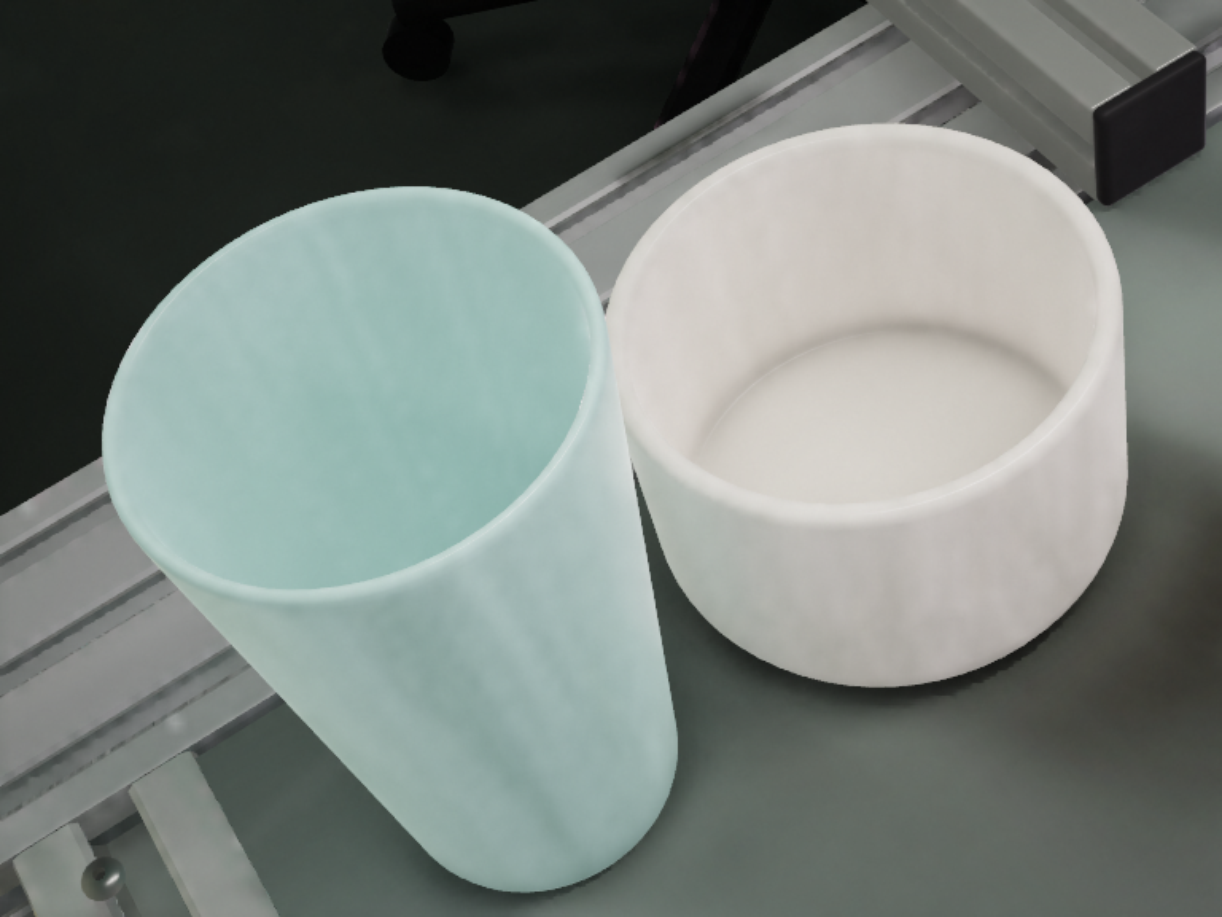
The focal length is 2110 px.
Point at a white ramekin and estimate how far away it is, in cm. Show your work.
Pixel: (904, 333)
Edge pixels: (832, 129), (930, 681)
Size in pixels = √((930 − 832)² + (681 − 129)²) = 561 px
True size ≈ 11.4 cm
Distance = focal length × true size / size in pixels = 2110 × 11.4 / 561 = 42.9 cm
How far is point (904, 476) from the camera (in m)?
0.453
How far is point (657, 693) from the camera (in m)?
0.398
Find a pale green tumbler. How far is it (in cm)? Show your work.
Pixel: (408, 352)
Edge pixels: (273, 690), (614, 368)
Size in pixels = √((614 − 273)² + (690 − 368)²) = 469 px
True size ≈ 7.8 cm
Distance = focal length × true size / size in pixels = 2110 × 7.8 / 469 = 35.1 cm
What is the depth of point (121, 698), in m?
0.469
